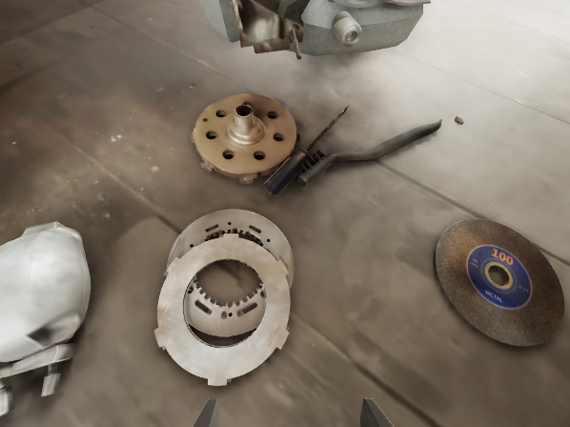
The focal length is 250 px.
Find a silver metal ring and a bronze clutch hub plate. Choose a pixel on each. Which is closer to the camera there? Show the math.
Silver metal ring: pixel (187, 266), depth ≈ 19.1 cm
Bronze clutch hub plate: pixel (243, 111), depth ≈ 23.5 cm
Compare the depths: 19.1 < 23.5
Closer to the camera: silver metal ring
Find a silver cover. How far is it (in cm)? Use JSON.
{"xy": [38, 302], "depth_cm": 14.2}
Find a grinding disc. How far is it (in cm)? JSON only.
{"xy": [479, 303], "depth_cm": 19.0}
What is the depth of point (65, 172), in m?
0.23
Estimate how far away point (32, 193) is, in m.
0.22
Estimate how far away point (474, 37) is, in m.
0.35
